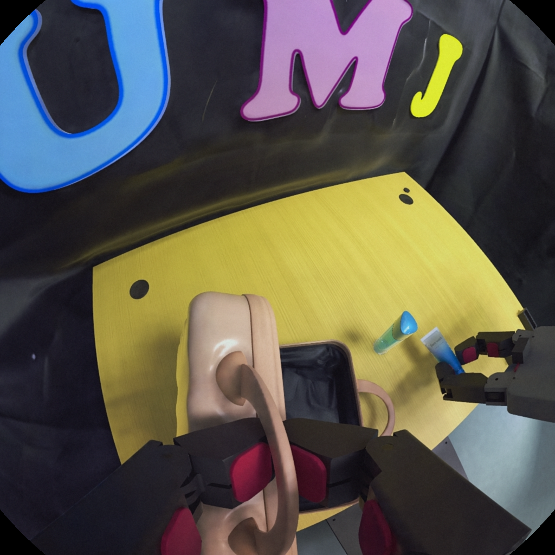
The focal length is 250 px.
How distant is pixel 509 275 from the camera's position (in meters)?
0.851

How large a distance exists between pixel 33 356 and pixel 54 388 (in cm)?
11.8

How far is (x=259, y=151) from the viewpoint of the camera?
467 mm

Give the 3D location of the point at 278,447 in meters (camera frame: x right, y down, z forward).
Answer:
(0.000, 0.080, 0.099)

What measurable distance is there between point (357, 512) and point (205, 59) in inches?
45.10

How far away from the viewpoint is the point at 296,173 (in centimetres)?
58.0

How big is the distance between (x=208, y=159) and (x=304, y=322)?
1.281ft

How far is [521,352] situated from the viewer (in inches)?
9.36

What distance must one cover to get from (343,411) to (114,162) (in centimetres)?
57.5

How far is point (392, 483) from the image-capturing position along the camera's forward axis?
6.5 cm

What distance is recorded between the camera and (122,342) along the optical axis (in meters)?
0.485

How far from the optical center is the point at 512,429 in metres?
0.868

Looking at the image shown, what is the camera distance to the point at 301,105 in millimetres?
391

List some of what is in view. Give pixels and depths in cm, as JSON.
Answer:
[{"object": "blue green bottle", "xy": [379, 344], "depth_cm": 46.4}]

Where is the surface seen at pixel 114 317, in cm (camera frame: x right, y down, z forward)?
(-40.0, 9.9, 51.7)

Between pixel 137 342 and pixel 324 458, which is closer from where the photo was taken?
pixel 324 458

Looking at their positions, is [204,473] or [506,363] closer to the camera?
[204,473]

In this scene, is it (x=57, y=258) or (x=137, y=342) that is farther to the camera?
(x=137, y=342)
